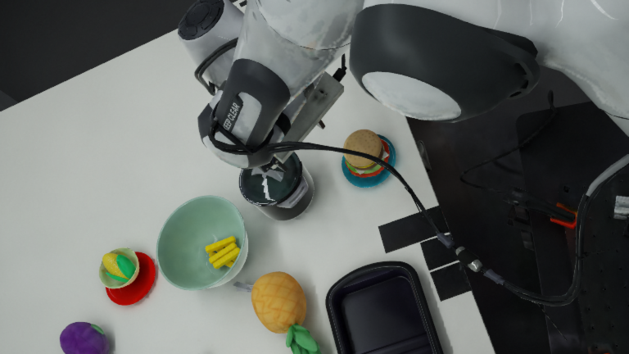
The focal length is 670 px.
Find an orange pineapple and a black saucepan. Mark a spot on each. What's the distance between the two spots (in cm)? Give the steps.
Orange pineapple: at (278, 299), depth ≈ 104.6 cm
Black saucepan: at (292, 201), depth ≈ 110.9 cm
Offset in the image plane ≈ 15.2 cm
Depth offset = 110.9 − 104.6 = 6.3 cm
Straight-line distance = √(offset in the image plane² + depth offset²) = √(15.2² + 6.3²) = 16.5 cm
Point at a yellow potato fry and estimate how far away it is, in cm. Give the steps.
Location: (209, 249)
Opposite edges: (205, 250), (234, 238)
Size in pixels = √((234 − 205)² + (250 − 238)²) = 31 px
True size ≈ 5.5 cm
Distance = focal length × true size / size in pixels = 670 × 5.5 / 31 = 118.9 cm
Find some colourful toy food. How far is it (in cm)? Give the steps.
Location: (122, 270)
Opposite edges: (111, 278), (123, 254)
Size in pixels = √((123 − 111)² + (278 − 254)²) = 27 px
True size ≈ 4.8 cm
Distance = focal length × true size / size in pixels = 670 × 4.8 / 27 = 119.1 cm
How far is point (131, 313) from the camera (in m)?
1.22
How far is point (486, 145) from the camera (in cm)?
196.8
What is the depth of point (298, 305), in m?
1.06
